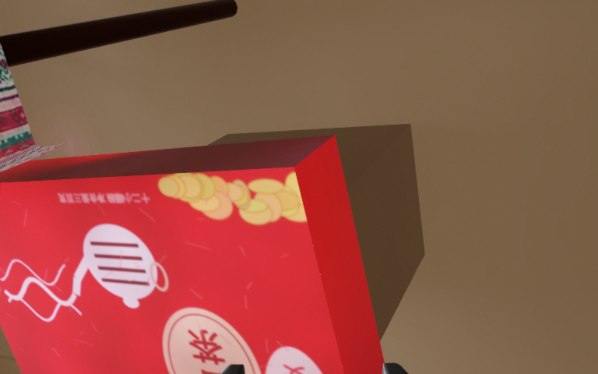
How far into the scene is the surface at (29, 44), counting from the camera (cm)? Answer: 52.8 centimetres
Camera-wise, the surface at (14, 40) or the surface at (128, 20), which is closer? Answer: The surface at (14, 40)
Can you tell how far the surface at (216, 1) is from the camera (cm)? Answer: 80.1 centimetres
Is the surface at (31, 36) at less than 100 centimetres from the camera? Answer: Yes
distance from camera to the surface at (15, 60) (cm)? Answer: 51.9 centimetres
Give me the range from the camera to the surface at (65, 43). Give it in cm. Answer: 56.4 centimetres
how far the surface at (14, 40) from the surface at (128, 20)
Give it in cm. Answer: 15.1 centimetres
